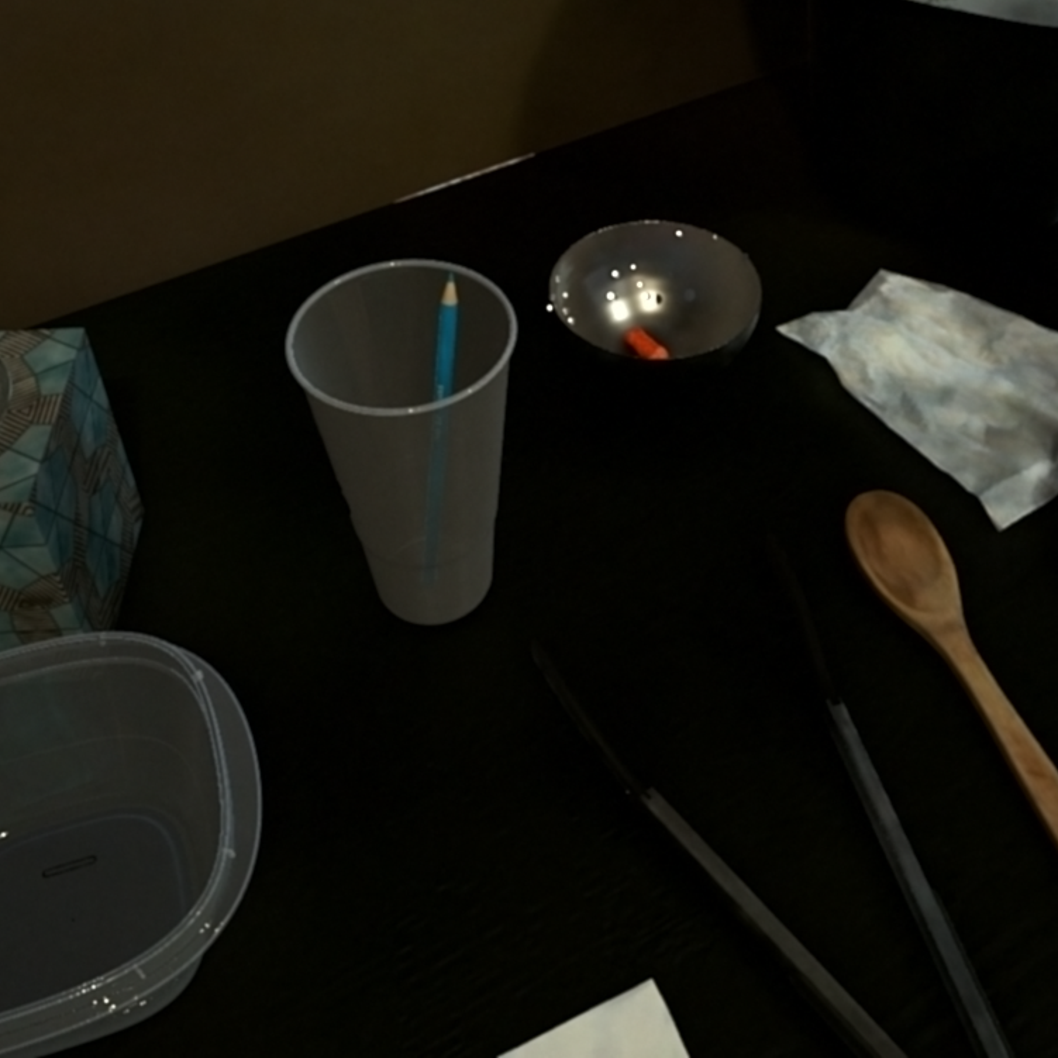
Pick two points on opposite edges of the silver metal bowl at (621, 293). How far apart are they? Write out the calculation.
Physical size ≈ 12.4 cm
Edge pixels: (548, 307), (760, 307)
Size in the image = 760 - 548 = 212 px
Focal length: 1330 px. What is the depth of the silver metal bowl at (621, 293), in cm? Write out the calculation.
Distance from the camera = focal length * physical size / size in the image = 1330 * 12.4 / 212 = 77.8 cm
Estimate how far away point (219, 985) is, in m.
0.536
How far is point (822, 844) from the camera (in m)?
0.578
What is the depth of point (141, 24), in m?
0.765
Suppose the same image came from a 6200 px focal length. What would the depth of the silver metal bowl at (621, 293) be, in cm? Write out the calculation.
Distance from the camera = focal length * physical size / size in the image = 6200 * 12.4 / 212 = 362.6 cm
